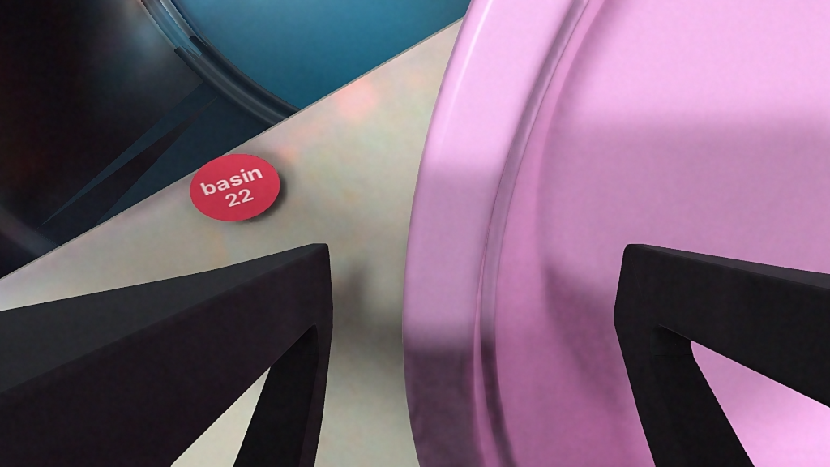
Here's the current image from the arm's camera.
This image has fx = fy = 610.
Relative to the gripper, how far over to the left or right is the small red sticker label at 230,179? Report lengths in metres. left by 0.058
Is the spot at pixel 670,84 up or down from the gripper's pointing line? up
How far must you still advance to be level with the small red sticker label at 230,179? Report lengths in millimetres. 66
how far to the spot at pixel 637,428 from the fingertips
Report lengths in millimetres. 109
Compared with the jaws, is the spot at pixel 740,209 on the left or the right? right
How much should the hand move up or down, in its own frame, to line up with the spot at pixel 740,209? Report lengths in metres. down by 0.013
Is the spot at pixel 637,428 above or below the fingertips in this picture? below
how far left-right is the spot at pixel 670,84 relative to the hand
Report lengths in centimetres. right by 5.2
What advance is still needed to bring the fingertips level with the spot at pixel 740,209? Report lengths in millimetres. 60
